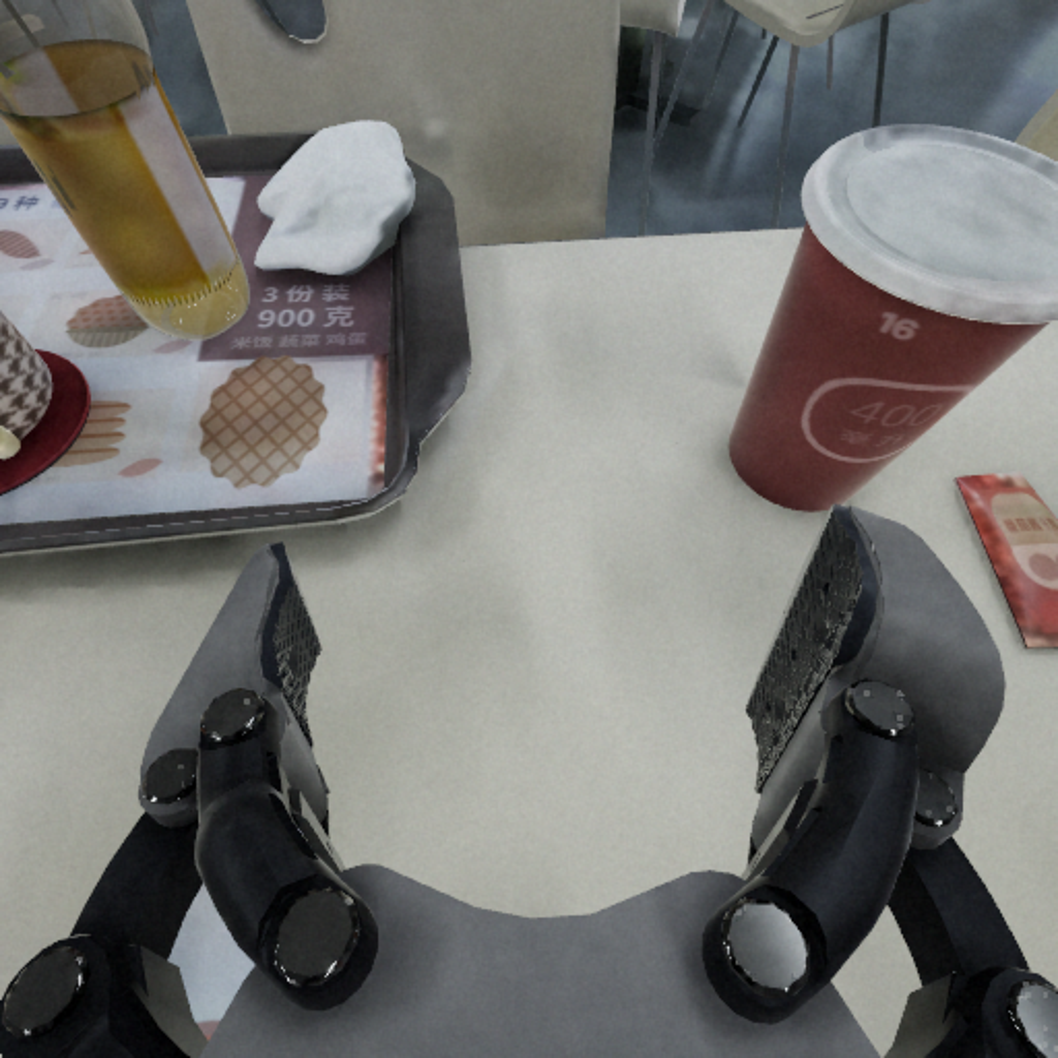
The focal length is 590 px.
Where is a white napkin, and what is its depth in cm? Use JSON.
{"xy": [331, 228], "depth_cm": 31.6}
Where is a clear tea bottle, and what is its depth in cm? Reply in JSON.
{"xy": [184, 255], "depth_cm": 26.0}
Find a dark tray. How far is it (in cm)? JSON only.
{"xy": [428, 381], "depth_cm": 27.4}
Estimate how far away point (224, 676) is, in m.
0.09
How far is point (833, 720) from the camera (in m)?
0.07
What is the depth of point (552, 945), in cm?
6.1
